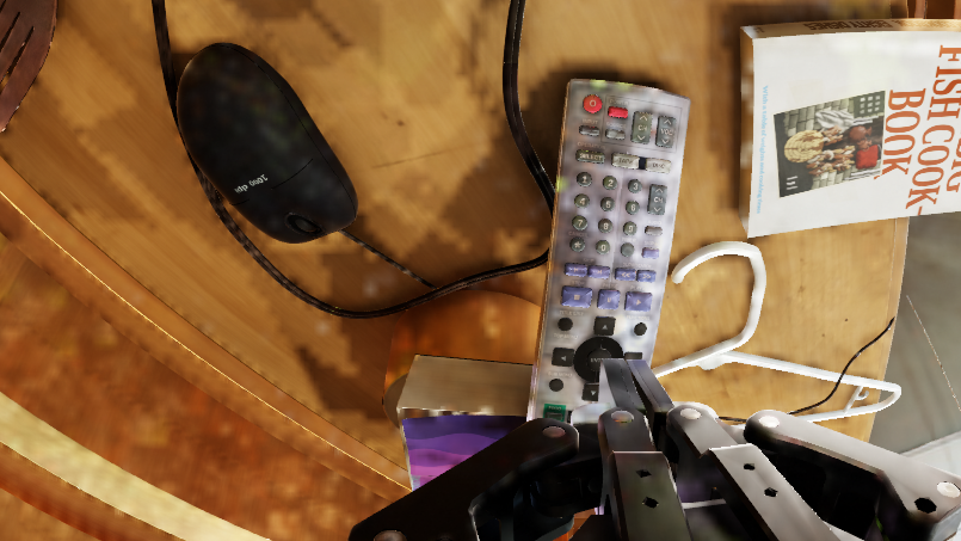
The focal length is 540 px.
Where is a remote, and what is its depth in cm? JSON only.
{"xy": [640, 152], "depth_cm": 20.3}
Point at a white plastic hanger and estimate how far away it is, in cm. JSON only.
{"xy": [722, 356], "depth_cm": 34.4}
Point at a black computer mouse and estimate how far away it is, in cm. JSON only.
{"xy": [220, 94], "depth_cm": 18.1}
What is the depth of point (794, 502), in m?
0.08
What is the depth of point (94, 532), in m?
0.23
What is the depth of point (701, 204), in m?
0.25
